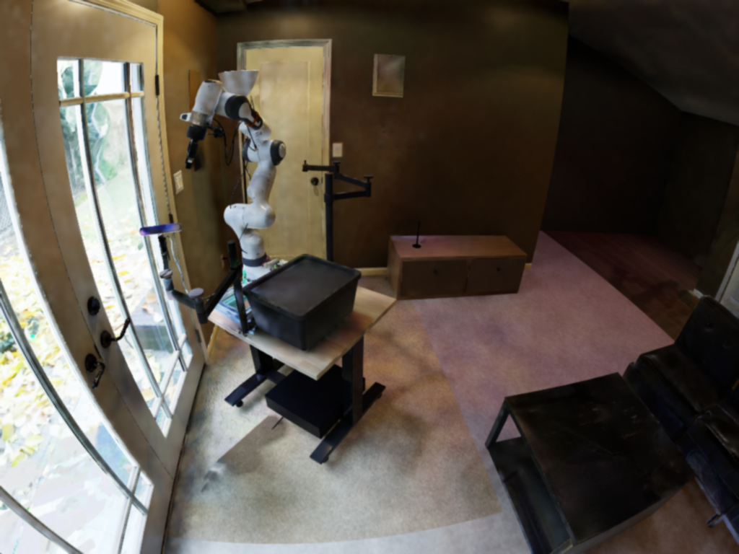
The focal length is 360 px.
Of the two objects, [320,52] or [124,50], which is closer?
[124,50]

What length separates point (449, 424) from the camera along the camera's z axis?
6.159 feet

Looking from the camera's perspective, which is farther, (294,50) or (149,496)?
(294,50)

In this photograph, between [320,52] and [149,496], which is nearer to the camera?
[149,496]

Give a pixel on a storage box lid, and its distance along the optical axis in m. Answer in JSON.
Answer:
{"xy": [315, 274], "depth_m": 1.503}

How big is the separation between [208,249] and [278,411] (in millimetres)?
1314

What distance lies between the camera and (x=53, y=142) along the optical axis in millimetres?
693

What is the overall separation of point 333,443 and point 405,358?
904 millimetres

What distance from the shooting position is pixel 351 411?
1.683 m

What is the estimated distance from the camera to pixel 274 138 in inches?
105.00

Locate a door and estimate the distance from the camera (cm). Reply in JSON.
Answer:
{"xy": [100, 219], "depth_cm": 101.3}

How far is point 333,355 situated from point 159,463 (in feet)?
3.283

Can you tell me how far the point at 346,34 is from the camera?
7.611ft

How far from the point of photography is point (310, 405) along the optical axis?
170.8 centimetres

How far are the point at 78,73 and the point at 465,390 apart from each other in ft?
8.175

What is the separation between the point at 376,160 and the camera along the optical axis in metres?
2.873

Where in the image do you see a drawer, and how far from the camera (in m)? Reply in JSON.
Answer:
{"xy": [408, 270], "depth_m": 2.869}

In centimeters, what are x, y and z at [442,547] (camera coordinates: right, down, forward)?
(32.3, 119.7, 122.9)

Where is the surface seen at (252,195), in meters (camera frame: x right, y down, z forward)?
(-0.536, -0.371, 1.535)

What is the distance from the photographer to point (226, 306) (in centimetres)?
151.6

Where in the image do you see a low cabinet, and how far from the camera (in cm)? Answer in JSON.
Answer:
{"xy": [397, 250], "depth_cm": 292.8}
